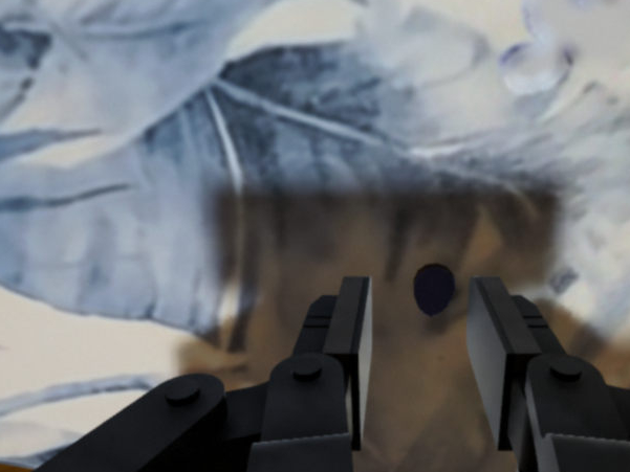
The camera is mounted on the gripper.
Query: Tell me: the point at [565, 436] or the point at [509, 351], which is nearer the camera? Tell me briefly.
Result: Going with the point at [565, 436].
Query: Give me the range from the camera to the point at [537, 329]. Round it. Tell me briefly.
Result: 10cm, roughly.
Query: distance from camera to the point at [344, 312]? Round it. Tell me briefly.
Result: I'd estimate 10cm.
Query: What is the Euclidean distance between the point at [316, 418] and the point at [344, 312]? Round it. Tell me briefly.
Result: Around 3cm, point to point.
